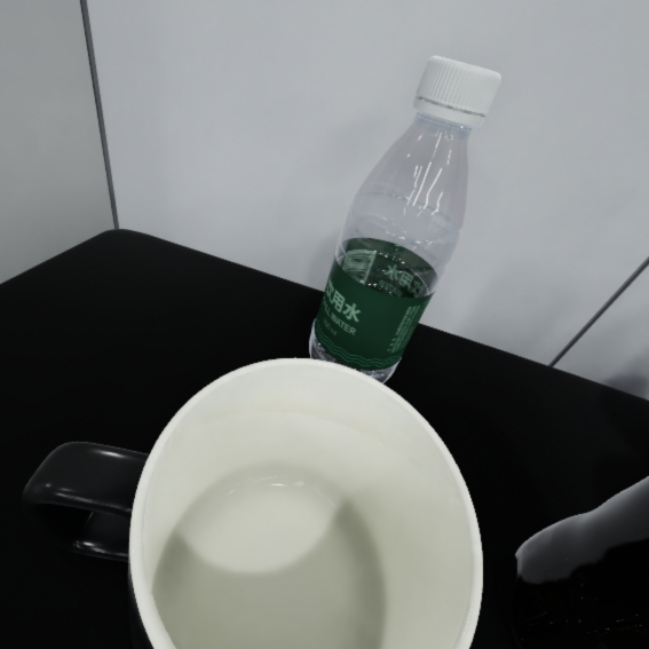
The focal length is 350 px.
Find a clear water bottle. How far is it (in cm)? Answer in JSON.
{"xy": [421, 226], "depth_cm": 15.3}
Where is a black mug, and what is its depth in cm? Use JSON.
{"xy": [303, 571], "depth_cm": 14.1}
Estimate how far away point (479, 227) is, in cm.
24.5
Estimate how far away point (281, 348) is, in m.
0.243
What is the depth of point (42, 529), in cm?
10.0
